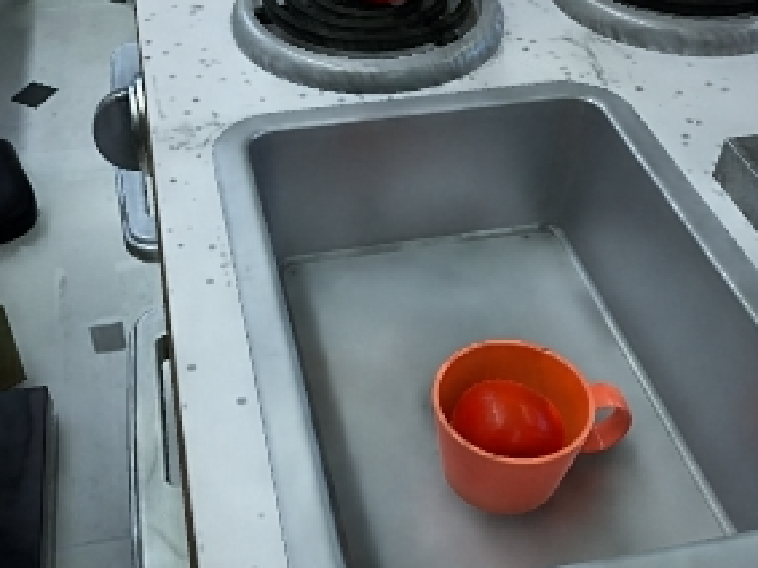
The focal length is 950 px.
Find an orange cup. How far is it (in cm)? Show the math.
Location: (518, 360)
Edges: (444, 472), (573, 367)
Apparent size = √((573 − 444)² + (472 − 367)²) = 166 px
Real size ≈ 6.1 cm
Distance = focal length × real size / apparent size = 950 × 6.1 / 166 = 34.9 cm
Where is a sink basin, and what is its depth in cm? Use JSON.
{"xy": [705, 379], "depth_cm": 35.7}
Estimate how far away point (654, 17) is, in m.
0.456
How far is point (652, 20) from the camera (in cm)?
45.5
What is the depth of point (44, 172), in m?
1.323
